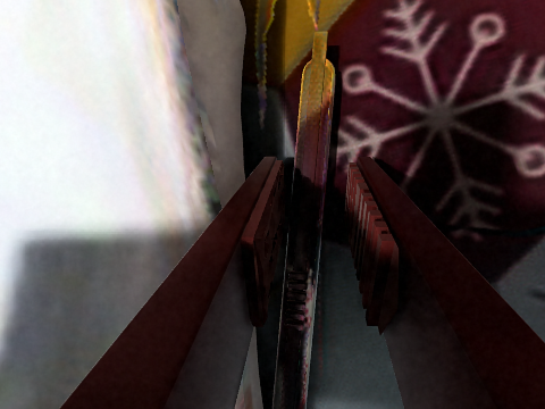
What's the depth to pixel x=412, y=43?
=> 7.8 centimeters
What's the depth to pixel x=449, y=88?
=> 7.5 centimeters
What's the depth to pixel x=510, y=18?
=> 7.1 centimeters
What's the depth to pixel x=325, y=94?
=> 7.5 centimeters
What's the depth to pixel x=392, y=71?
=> 8.0 centimeters
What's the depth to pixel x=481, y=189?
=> 7.2 centimeters
